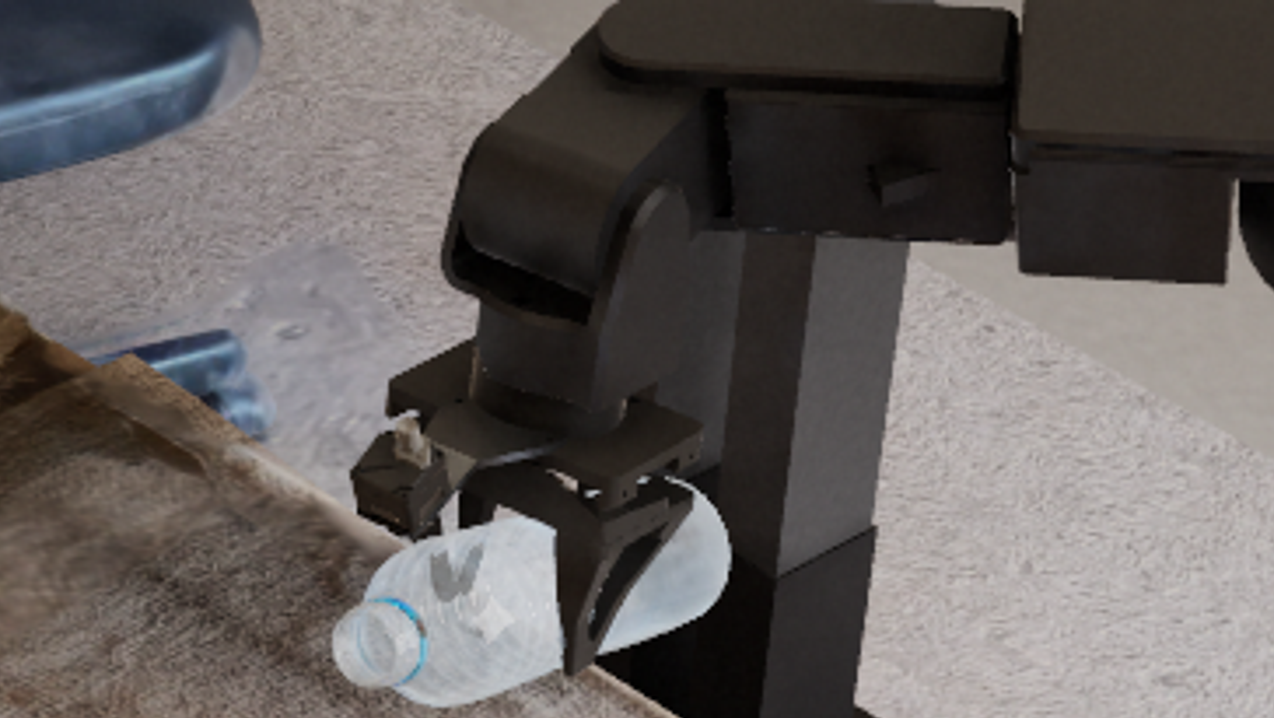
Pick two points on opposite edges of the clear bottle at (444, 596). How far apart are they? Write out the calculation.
Actual size: about 6.2 cm
Opposite edges: (430, 538), (471, 703)
Size in the image = sqrt((471 - 430)^2 + (703 - 538)^2) = 170 px
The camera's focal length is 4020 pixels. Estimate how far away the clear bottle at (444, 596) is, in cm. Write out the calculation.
Distance = focal length * actual size / size in the image = 4020 * 6.2 / 170 = 146.6 cm
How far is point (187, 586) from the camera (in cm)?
167.6
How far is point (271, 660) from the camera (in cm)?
164.1
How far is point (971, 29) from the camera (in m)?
1.43
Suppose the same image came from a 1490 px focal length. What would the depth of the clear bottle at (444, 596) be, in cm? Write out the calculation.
Distance = focal length * actual size / size in the image = 1490 * 6.2 / 170 = 54.3 cm
